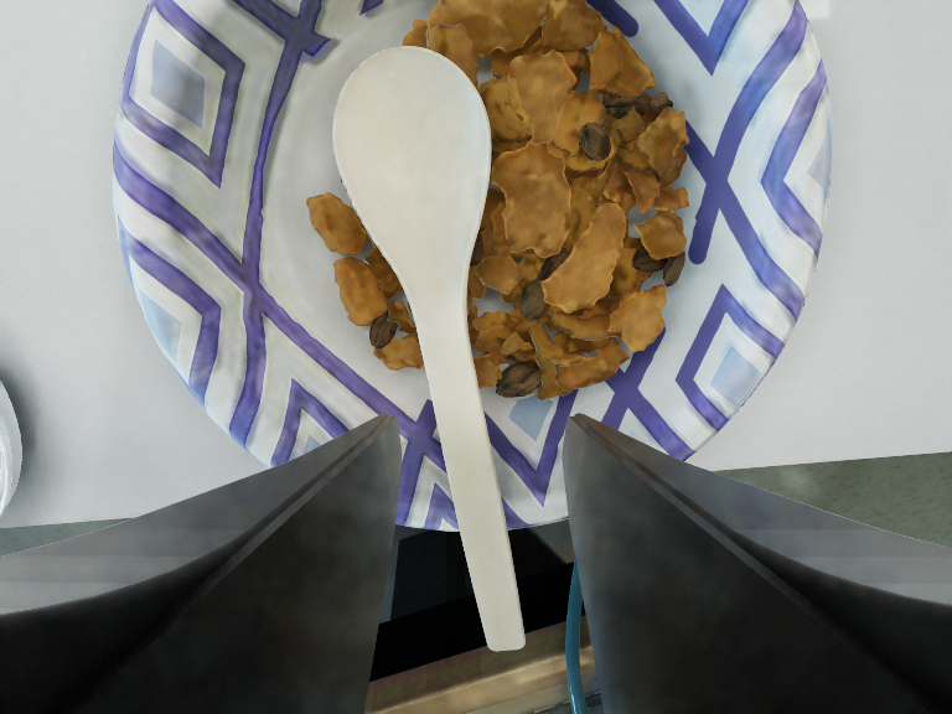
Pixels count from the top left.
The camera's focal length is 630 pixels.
**What's the physical length of the bran flake at column 541, row 180, in inches? Round it.**
About 1 in.

**Checking: how far is the bran flake at column 541, row 180 from my camera right now, in inches? Round it.**
About 6 in.

